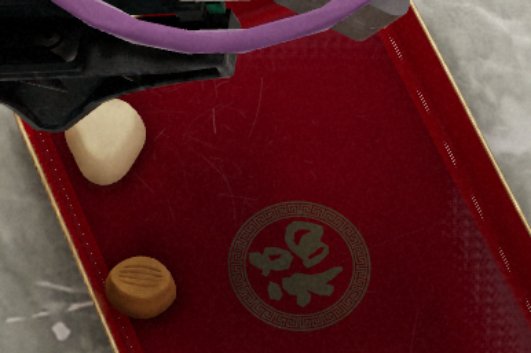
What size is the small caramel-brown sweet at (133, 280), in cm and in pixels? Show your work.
True size ≈ 2.5 cm
Opposite edges: (117, 265), (163, 310)
Size in pixels = sqrt((163 - 117)^2 + (310 - 265)^2) = 64 px
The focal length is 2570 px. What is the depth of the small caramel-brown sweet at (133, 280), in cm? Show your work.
Depth = focal length * true size / size in pixels = 2570 * 2.5 / 64 = 100.4 cm
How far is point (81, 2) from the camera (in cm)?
70.3
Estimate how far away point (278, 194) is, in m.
1.01
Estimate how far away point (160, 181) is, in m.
1.01
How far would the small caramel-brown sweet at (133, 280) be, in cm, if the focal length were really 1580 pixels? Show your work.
Depth = focal length * true size / size in pixels = 1580 * 2.5 / 64 = 61.7 cm
